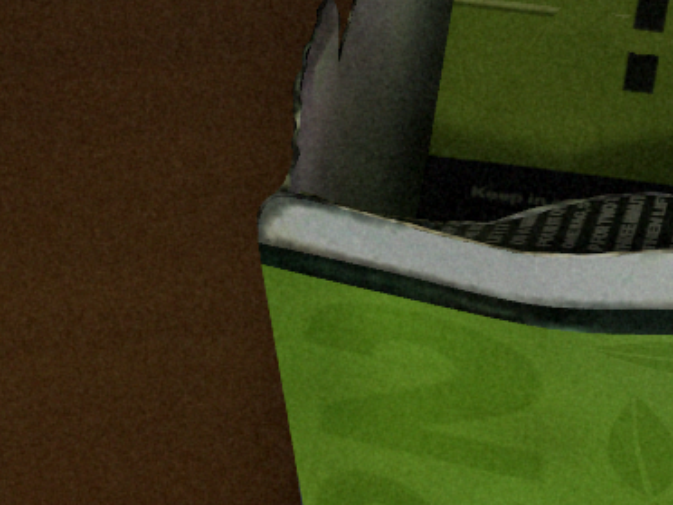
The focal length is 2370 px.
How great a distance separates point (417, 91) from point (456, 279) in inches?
4.04

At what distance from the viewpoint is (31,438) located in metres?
0.380

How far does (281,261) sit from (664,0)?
0.105m

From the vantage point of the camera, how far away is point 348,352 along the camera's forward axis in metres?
0.301

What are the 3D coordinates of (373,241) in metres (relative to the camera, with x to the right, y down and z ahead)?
(0.004, -0.001, 0.283)

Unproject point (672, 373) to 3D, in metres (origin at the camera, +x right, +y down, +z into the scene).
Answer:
(0.041, 0.015, 0.286)

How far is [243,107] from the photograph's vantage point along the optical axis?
1.403 feet

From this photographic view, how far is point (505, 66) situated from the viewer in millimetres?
372

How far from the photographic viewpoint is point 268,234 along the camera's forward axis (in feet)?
0.948

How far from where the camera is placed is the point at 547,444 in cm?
30.2

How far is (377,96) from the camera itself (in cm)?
36.2

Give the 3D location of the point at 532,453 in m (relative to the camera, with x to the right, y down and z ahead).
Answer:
(0.025, 0.026, 0.304)

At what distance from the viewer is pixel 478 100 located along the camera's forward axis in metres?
0.372

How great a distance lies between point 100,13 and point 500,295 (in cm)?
18.5

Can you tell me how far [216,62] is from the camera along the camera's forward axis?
1.431ft
